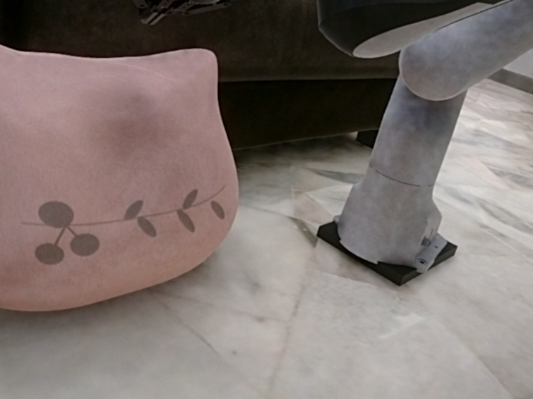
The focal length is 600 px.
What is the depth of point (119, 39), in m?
0.803
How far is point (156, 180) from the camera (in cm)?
70.7
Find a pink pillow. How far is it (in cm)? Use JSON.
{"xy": [63, 137], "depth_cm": 64.1}
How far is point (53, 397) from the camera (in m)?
0.595
